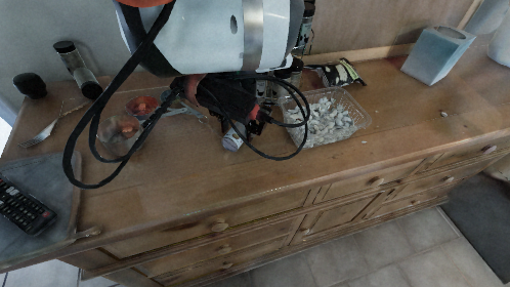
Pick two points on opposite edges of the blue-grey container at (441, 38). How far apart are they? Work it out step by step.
Real size: about 13.8 cm
Edges: (416, 40), (455, 63)
Size in pixels = sqrt((455 - 416)^2 + (63 - 40)^2) = 45 px
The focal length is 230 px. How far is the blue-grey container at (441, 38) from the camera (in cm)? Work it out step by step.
Distance from the camera = focal length * real size / size in pixels = 230 * 13.8 / 45 = 70.5 cm
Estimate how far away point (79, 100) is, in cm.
58.0
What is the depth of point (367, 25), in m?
0.694
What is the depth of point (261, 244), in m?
0.918
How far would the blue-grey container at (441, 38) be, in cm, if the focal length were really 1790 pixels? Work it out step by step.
Distance from the camera = focal length * real size / size in pixels = 1790 * 13.8 / 45 = 548.9 cm
